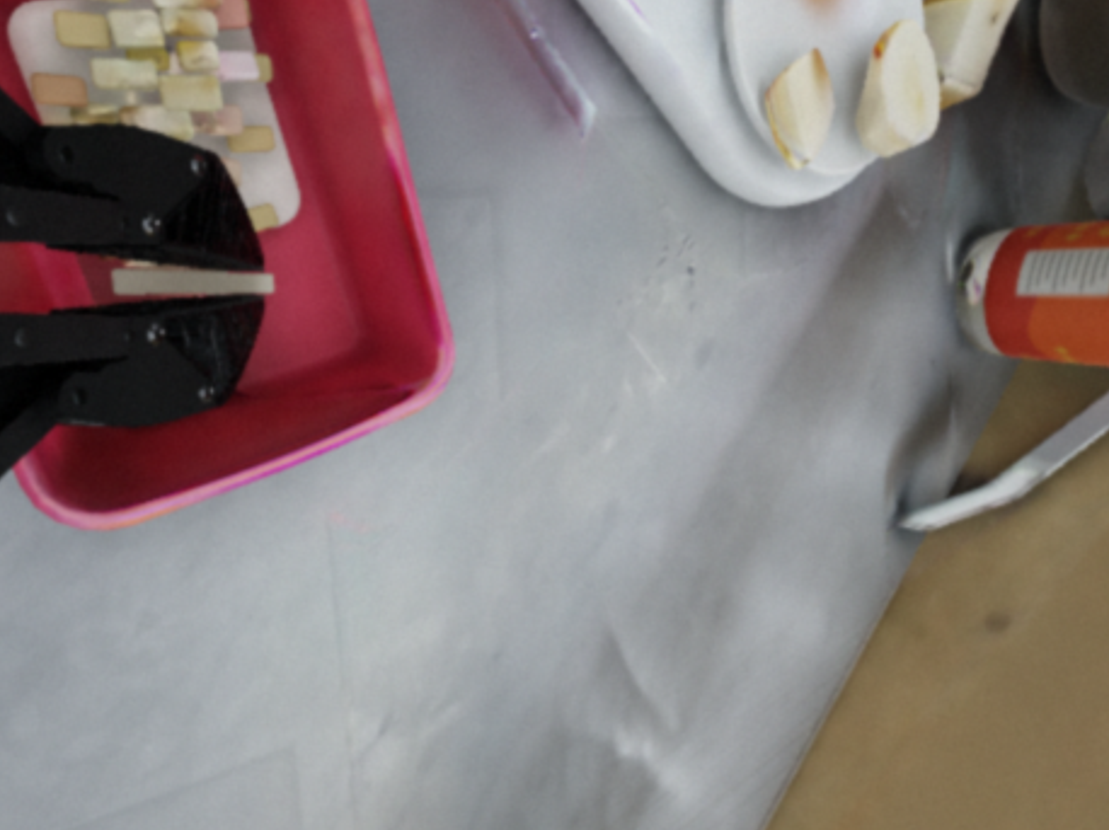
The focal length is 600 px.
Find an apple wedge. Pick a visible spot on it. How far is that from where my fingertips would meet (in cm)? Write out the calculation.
Where the fingertips would meet: at (249, 282), depth ≈ 19.9 cm
Apple wedge: at (797, 117), depth ≈ 28.0 cm
Forward = object depth − fingertip depth = 28.0 − 19.9 = 8.1 cm
Right of the fingertips ≈ 22.5 cm
Down from the fingertips ≈ -8.7 cm
Distance = √(forward² + right² + down²) = √(8.1² + 22.5² + (-8.7)²) = 25.4 cm
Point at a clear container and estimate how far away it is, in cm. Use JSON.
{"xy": [1013, 291], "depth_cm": 40.2}
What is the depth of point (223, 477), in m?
0.186
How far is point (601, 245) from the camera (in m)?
0.310
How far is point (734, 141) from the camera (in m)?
0.306
